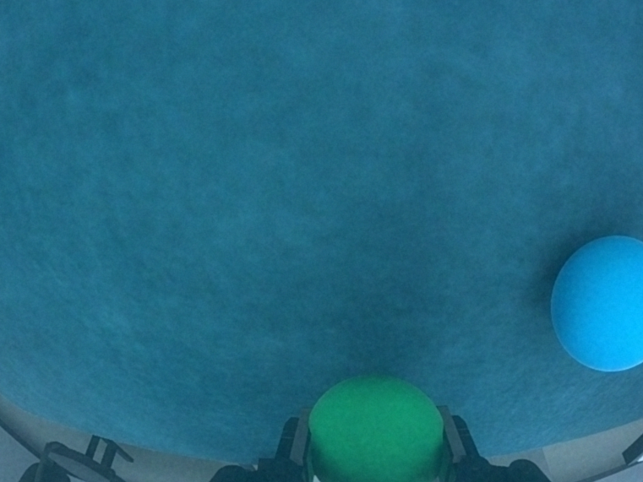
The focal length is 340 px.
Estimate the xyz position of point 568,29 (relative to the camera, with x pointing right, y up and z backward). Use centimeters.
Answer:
(8.6, 8.1, -8.6)

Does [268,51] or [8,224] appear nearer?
[268,51]

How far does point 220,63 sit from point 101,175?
2.90 inches

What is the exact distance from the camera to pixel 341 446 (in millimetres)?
111

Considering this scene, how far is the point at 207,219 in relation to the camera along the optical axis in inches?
5.52

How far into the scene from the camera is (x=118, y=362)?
0.204 meters

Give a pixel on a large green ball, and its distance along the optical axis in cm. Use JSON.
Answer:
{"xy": [379, 454], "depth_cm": 10.6}

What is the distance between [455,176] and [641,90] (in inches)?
3.85

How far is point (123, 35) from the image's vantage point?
0.327 feet

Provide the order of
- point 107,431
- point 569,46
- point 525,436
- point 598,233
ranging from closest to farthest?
point 569,46
point 598,233
point 525,436
point 107,431

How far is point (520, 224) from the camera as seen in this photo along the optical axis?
0.131 m

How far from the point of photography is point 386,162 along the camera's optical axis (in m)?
0.123

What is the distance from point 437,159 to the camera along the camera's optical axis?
0.121 meters

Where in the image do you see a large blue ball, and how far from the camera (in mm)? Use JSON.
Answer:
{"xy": [595, 321], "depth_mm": 97}

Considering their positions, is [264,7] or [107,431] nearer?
[264,7]

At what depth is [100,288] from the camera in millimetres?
167

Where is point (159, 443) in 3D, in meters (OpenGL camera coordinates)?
(-0.169, -0.197, -0.278)

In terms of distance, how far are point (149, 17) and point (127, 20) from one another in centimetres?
1.0

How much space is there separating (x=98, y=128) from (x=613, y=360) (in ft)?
0.751
